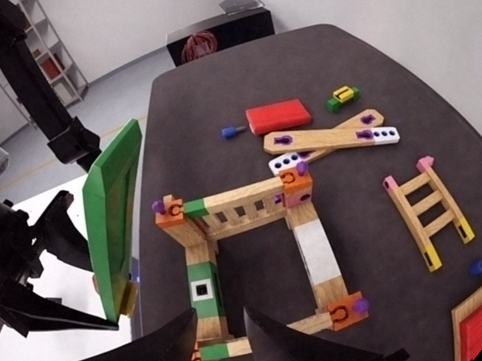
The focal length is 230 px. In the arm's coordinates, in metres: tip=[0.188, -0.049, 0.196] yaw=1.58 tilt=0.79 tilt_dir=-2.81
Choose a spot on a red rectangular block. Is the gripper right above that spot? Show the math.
Red rectangular block: at (291, 117)
Going straight down, the gripper lands at: (263, 315)
Offset right in the picture ≈ 0.095 m
Offset up in the picture ≈ 0.322 m
Picture right, in the arm's axes = (cos(yaw), sin(yaw)) = (cos(1.58), sin(1.58)) = (-0.009, 1.000)
Picture up, in the arm's axes = (-sin(yaw), cos(yaw)) = (-1.000, -0.009)
Move = offset right · picture right + offset up · picture up = 0.095 · (-0.009, 1.000) + 0.322 · (-1.000, -0.009) = (-0.323, 0.092) m
New position = tip + move = (0.188, -0.049) + (-0.323, 0.092) = (-0.135, 0.043) m
Distance to move = √((-0.323)² + 0.092²) = 0.336 m
Lined up (within 0.02 m)? 0.336 ≥ 0.02, so no
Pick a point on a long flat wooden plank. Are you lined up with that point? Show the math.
Long flat wooden plank: at (340, 136)
Going straight down, the gripper lands at: (263, 315)
Offset right in the picture ≈ 0.168 m
Offset up in the picture ≈ 0.252 m
Picture right, in the arm's axes = (cos(yaw), sin(yaw)) = (cos(1.58), sin(1.58)) = (-0.009, 1.000)
Picture up, in the arm's axes = (-sin(yaw), cos(yaw)) = (-1.000, -0.009)
Move = offset right · picture right + offset up · picture up = 0.168 · (-0.009, 1.000) + 0.252 · (-1.000, -0.009) = (-0.254, 0.166) m
New position = tip + move = (0.188, -0.049) + (-0.254, 0.166) = (-0.066, 0.117) m
Distance to move = √((-0.254)² + 0.166²) = 0.303 m
Lined up (within 0.02 m)? 0.303 ≥ 0.02, so no
